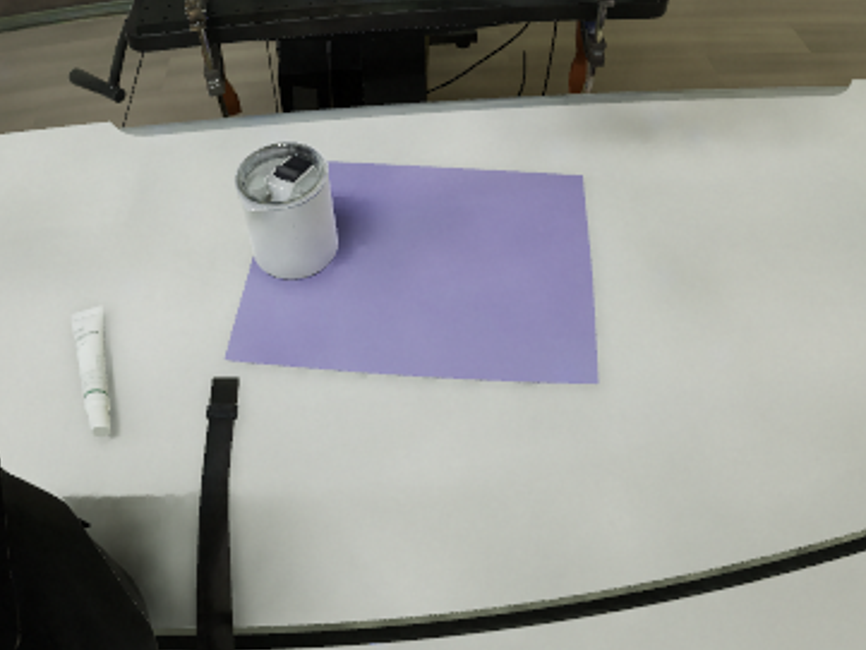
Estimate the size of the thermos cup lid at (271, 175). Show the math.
Real size ≈ 8.4 cm
Endpoints: (235, 180), (328, 169)
Apparent size = √((328 − 235)² + (180 − 169)²) = 94 px
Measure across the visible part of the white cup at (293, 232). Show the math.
Real size ≈ 8.0 cm
Endpoints: (252, 244), (335, 221)
Apparent size = √((335 − 252)² + (244 − 221)²) = 86 px
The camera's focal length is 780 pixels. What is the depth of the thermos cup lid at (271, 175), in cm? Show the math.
Depth = focal length × real size / apparent size = 780 × 8.4 / 94 = 69.7 cm
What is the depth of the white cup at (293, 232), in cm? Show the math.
Depth = focal length × real size / apparent size = 780 × 8.0 / 86 = 72.6 cm
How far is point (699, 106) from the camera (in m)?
0.942
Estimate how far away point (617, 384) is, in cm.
66.4
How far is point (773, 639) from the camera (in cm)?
50.6
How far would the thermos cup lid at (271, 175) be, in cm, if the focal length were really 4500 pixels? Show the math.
Depth = focal length × real size / apparent size = 4500 × 8.4 / 94 = 402.1 cm
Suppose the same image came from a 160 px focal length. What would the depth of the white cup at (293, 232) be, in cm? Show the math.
Depth = focal length × real size / apparent size = 160 × 8.0 / 86 = 14.9 cm
